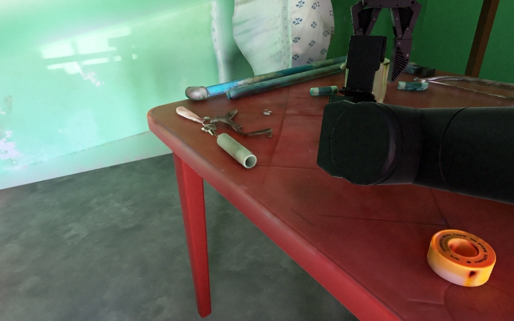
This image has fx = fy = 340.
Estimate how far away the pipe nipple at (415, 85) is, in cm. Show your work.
Real span ≈ 7.2 cm
Edges: (398, 85), (427, 86)
Span in pixels = √((427 - 398)² + (86 - 85)²) = 29 px
Distance from the camera = focal length · real span / span in pixels = 340 · 7.2 / 29 = 84.4 cm
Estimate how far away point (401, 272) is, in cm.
35.4
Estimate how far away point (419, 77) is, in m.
1.002
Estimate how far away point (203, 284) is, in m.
1.086
